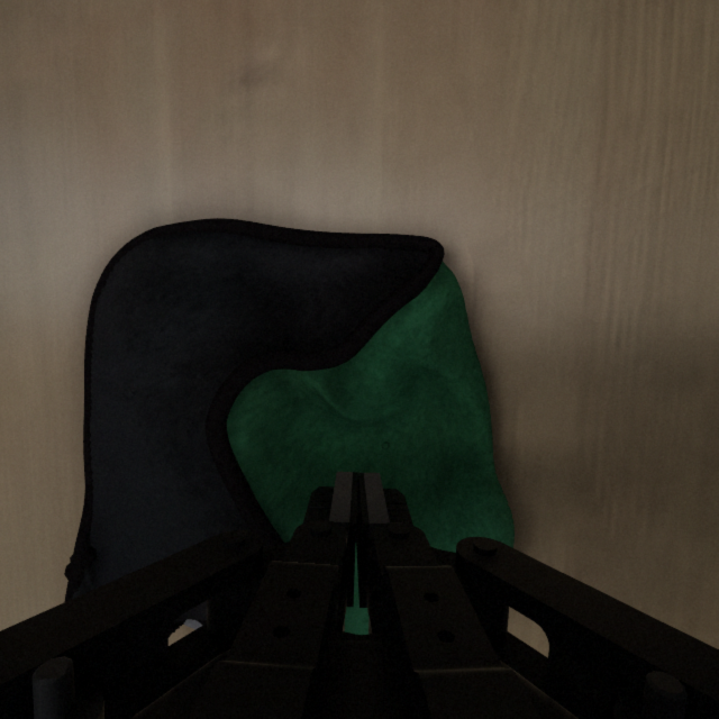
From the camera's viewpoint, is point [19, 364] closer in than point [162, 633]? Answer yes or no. No
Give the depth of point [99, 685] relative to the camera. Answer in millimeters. Close to 77 mm.
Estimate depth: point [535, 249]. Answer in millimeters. 209 mm.
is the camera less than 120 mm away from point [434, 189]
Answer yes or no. No
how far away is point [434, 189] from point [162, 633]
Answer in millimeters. Somewhere around 184 mm.
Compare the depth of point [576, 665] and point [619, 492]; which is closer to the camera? Point [576, 665], I think.
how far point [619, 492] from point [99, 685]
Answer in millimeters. Best guess: 218 mm.
